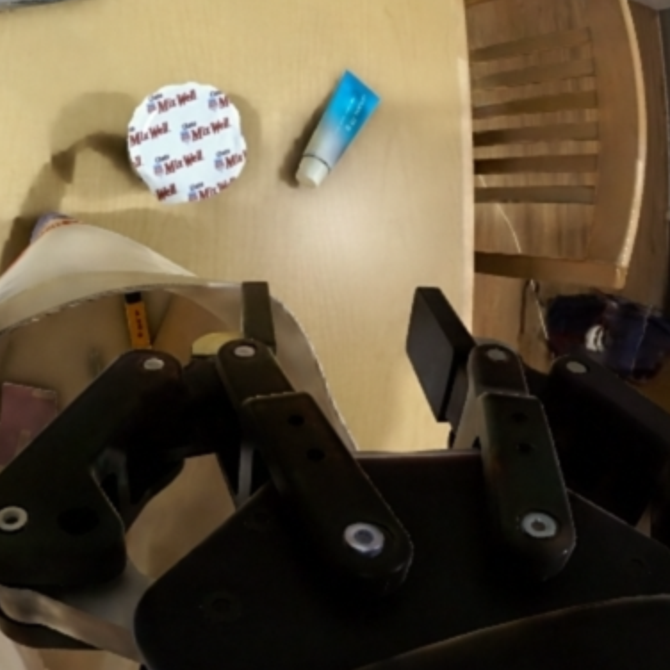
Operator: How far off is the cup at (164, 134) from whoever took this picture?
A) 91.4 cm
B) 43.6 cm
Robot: B
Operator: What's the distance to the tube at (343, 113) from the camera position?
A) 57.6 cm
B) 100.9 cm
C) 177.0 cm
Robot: A
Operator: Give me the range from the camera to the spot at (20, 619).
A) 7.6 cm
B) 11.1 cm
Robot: A
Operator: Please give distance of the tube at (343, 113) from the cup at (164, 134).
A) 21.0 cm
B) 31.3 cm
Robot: A
